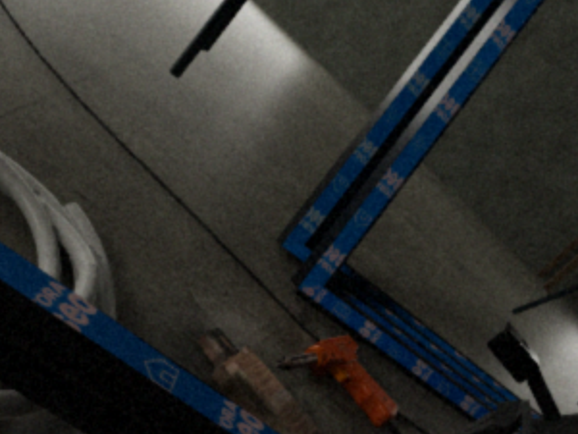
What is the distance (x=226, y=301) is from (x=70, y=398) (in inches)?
12.65

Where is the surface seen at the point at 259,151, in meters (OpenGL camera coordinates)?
(-0.067, 0.150, -1.331)

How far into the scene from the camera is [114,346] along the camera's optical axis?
0.37 metres

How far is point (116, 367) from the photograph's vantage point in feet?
1.20

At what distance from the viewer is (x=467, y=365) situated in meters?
1.07

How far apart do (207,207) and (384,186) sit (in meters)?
0.26

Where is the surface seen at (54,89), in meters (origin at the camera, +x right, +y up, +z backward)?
(-0.316, 0.172, -0.809)

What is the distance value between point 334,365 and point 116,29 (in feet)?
3.02

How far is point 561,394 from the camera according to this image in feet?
5.40

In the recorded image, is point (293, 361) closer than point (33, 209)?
No

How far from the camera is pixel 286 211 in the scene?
3.682ft

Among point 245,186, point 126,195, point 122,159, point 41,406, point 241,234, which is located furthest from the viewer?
point 245,186

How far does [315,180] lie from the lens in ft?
4.96

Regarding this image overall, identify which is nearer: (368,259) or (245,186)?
(245,186)

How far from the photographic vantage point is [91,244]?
0.55 m

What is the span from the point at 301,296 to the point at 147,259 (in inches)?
10.40

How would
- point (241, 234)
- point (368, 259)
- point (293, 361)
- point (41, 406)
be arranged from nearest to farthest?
point (41, 406), point (293, 361), point (241, 234), point (368, 259)

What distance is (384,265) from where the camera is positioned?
1339mm

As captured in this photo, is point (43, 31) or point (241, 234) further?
point (43, 31)

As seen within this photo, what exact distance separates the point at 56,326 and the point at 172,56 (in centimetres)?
118.6

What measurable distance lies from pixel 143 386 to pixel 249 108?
4.303 ft

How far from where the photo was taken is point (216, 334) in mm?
574

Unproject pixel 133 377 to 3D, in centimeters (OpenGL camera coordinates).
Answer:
(-9.7, -10.1, -36.9)
